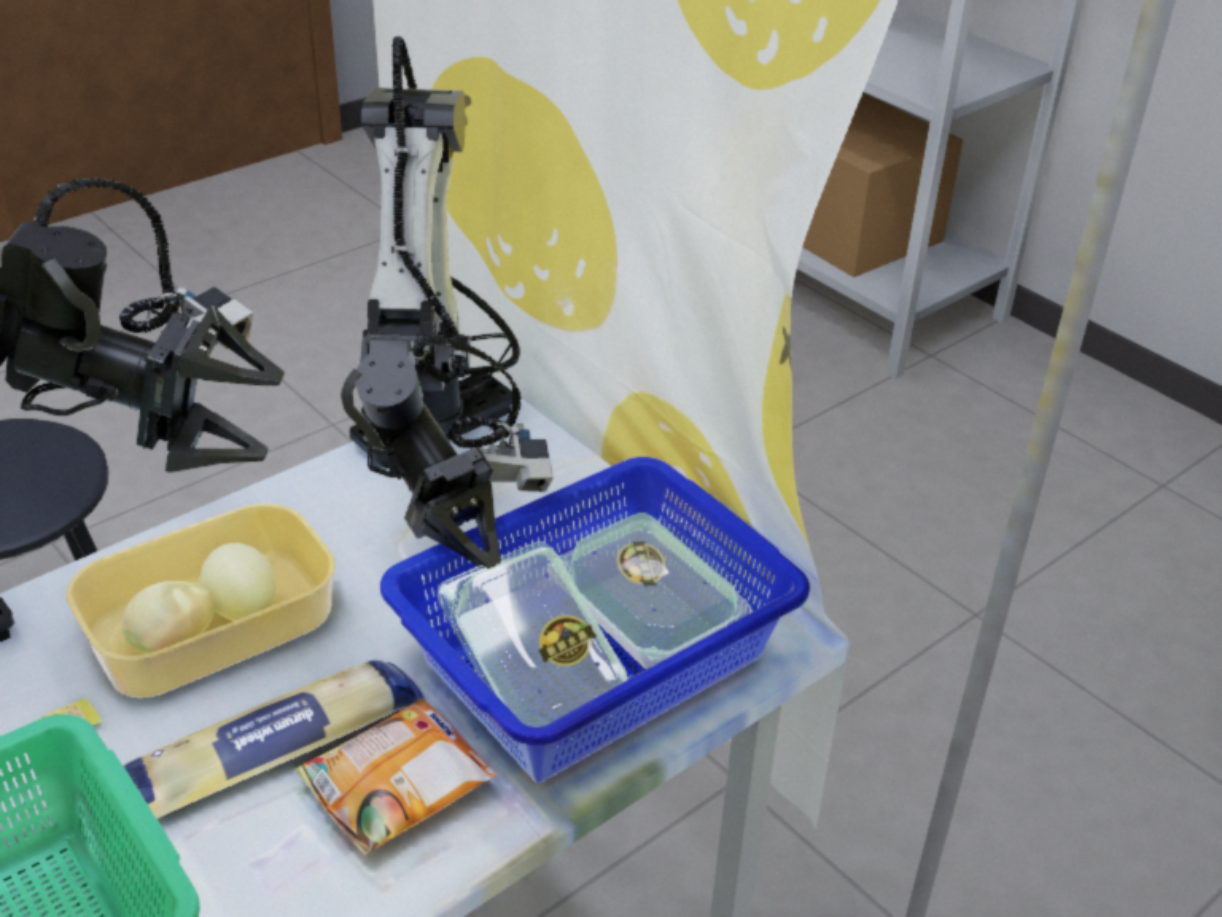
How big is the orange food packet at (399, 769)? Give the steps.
True span ~ 13.7 cm
Edges: (328, 812), (459, 734)
Apparent span = sqrt((459 - 328)**2 + (812 - 734)**2) = 152 px
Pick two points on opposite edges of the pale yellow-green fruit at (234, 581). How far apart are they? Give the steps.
True span ~ 6.5 cm
Edges: (210, 594), (270, 564)
Apparent span = sqrt((270 - 210)**2 + (594 - 564)**2) = 67 px
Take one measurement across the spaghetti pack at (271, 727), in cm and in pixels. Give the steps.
True span ~ 5.8 cm
Edges: (261, 703), (286, 760)
Apparent span = sqrt((286 - 261)**2 + (760 - 703)**2) = 62 px
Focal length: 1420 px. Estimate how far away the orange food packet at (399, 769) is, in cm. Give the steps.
Depth = focal length * true span / apparent span = 1420 * 13.7 / 152 = 128.0 cm
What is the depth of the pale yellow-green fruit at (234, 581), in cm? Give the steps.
Depth = focal length * true span / apparent span = 1420 * 6.5 / 67 = 137.8 cm
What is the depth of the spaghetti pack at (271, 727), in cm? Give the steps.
Depth = focal length * true span / apparent span = 1420 * 5.8 / 62 = 132.8 cm
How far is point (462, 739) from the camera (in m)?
1.295
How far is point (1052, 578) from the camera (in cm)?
263.8
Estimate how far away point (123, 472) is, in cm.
280.9
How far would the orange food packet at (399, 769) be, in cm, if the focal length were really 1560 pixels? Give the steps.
Depth = focal length * true span / apparent span = 1560 * 13.7 / 152 = 140.6 cm
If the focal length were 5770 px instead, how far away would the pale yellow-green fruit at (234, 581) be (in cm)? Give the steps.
Depth = focal length * true span / apparent span = 5770 * 6.5 / 67 = 559.8 cm
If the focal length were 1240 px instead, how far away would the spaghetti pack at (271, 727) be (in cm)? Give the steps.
Depth = focal length * true span / apparent span = 1240 * 5.8 / 62 = 116.0 cm
